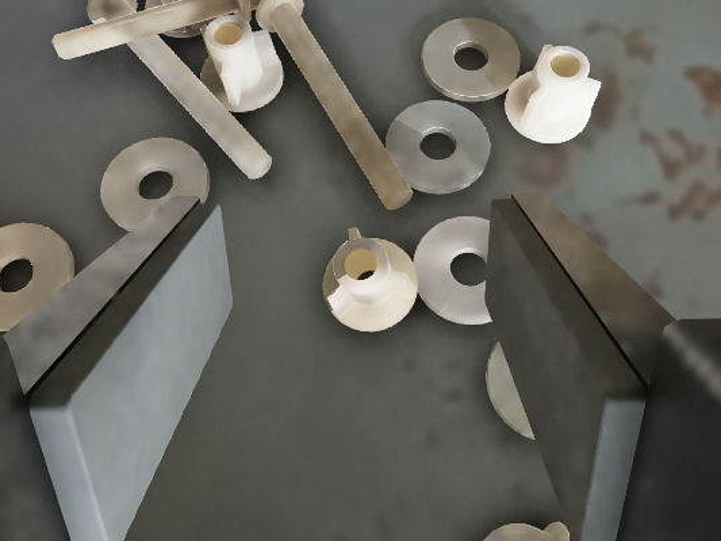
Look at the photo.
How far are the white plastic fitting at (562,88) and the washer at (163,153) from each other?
About 0.108 metres
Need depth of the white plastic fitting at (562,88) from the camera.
About 0.149 metres
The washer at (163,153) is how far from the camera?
About 0.162 metres
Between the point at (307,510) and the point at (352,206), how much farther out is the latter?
About 0.026 metres
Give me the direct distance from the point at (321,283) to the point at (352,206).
About 0.023 metres
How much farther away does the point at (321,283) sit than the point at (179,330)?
About 0.082 metres
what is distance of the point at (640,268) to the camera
About 0.150 metres
